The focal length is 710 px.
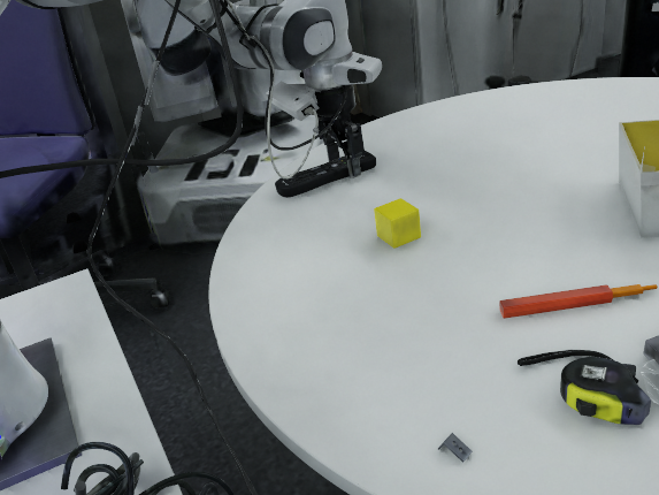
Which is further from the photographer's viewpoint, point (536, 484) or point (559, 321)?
point (559, 321)

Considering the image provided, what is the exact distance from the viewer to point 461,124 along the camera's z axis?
1.416 metres

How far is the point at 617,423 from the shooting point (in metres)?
0.701

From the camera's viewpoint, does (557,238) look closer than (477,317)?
No

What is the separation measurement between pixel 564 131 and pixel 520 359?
0.665m

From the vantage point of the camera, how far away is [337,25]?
1133mm

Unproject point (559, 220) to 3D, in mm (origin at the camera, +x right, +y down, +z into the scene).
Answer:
(341, -40, 1055)

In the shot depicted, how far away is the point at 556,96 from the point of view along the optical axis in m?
1.476

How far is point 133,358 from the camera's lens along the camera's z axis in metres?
2.064

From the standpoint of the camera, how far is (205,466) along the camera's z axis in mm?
1674

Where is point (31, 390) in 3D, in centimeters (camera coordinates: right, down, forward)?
(-31.8, 15.3, 74.5)

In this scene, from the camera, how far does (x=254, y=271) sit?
3.447 feet

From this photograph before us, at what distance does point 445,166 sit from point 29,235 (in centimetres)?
212.0

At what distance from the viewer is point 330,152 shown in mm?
1318

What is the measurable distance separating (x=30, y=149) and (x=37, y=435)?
5.000 ft

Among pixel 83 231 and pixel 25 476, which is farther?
pixel 83 231

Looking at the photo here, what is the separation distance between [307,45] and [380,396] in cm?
55.8
